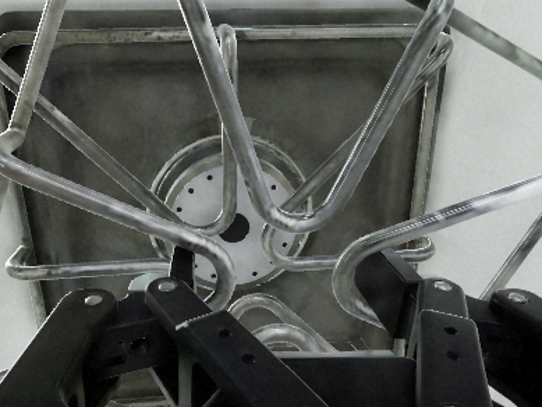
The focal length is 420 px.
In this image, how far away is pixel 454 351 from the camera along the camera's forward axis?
0.298 feet

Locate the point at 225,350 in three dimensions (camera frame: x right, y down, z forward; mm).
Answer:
(-9, 29, 83)

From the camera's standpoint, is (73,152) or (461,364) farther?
(73,152)

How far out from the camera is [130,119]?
0.741ft

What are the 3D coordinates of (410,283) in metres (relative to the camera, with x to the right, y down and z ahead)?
(0.042, 0.025, 0.134)

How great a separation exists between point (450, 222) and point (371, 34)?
0.106 metres

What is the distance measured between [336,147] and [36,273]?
172 mm

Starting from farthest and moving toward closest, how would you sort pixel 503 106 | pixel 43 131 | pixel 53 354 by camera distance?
pixel 503 106 → pixel 43 131 → pixel 53 354

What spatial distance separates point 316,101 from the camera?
0.793 ft

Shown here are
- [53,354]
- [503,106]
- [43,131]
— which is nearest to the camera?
[53,354]

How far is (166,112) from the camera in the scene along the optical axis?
22.8cm

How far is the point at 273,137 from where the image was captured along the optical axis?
240mm

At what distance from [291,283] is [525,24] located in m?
0.187

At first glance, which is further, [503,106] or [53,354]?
[503,106]

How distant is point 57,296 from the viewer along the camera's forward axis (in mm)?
228

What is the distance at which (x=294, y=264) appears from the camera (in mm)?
206

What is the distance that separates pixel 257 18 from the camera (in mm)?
204

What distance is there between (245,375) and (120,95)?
0.186 m

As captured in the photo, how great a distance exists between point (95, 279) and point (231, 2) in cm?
17.4

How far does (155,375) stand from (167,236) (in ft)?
0.139

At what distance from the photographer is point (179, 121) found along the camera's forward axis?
0.231 meters

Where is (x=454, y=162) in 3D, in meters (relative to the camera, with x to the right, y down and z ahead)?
(0.100, -0.022, 0.245)
